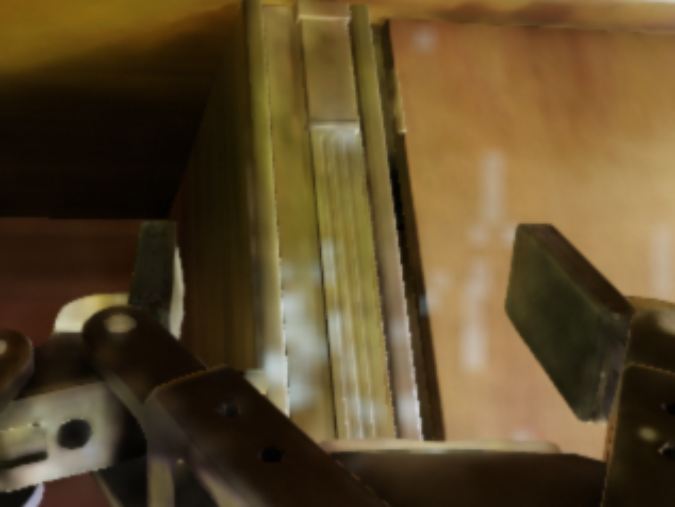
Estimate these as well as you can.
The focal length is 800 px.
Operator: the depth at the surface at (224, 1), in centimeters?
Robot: 26.4 centimeters
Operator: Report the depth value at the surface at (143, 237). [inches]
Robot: 5.9 inches
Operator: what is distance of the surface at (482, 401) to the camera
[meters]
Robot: 0.254 meters
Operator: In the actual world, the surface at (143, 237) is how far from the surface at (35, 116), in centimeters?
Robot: 21.2 centimeters
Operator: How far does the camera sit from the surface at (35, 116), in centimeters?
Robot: 33.1 centimeters
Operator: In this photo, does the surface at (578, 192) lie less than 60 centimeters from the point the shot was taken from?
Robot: yes
